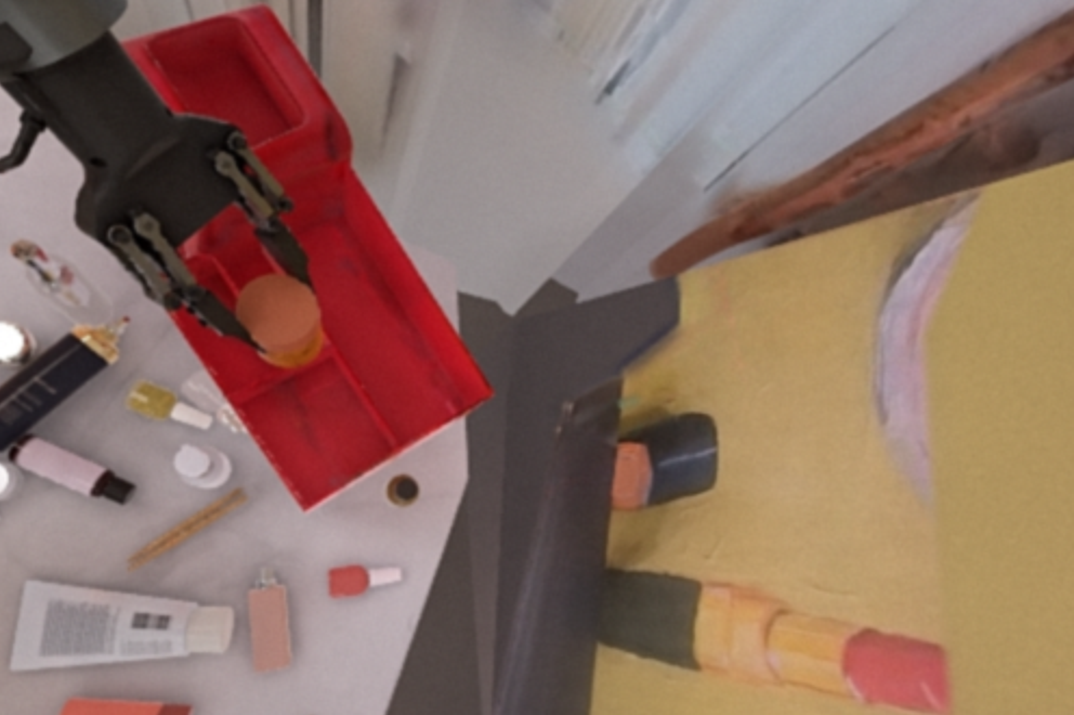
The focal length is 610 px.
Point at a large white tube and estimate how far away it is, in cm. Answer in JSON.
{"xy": [48, 609], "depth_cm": 55.5}
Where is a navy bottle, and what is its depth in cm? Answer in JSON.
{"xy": [11, 421], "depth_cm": 54.0}
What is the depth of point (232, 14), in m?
0.437
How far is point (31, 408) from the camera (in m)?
0.547
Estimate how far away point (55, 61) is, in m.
0.247
